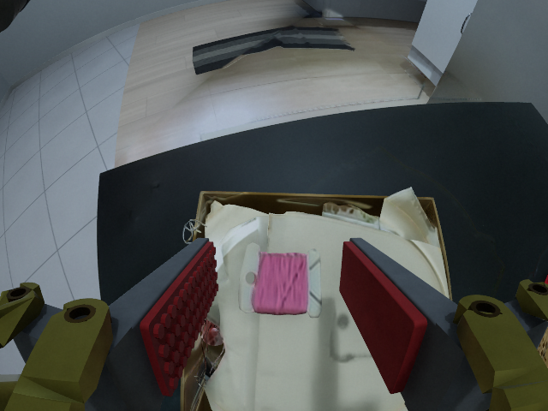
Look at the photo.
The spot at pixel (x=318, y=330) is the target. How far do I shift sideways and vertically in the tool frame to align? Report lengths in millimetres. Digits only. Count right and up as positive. [20, -39]
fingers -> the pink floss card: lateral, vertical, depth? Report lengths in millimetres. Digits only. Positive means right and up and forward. [9, -19, 23]
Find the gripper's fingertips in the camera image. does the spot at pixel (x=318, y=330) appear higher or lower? lower
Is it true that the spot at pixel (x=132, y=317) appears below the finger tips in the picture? yes
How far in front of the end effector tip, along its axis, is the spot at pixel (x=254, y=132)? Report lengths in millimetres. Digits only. 158
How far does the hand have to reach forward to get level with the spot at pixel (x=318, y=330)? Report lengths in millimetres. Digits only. 11
